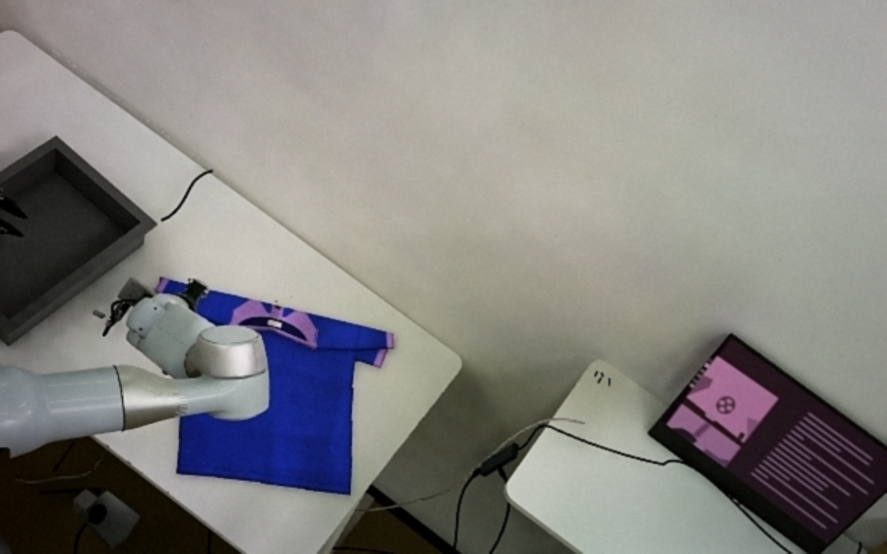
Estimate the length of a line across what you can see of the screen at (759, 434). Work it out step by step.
Actual span: about 35.9 cm
Opposite edges: (689, 382), (864, 512)
Span in pixels = sqrt((864 - 689)^2 + (512 - 382)^2) = 218 px
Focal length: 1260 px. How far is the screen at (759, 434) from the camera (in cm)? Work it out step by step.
Distance = focal length * actual span / span in pixels = 1260 * 35.9 / 218 = 207.5 cm
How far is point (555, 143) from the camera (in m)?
2.034
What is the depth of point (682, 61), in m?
1.794
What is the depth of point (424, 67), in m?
2.090
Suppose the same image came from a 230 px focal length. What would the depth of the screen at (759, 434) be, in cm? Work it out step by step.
Distance = focal length * actual span / span in pixels = 230 * 35.9 / 218 = 37.9 cm
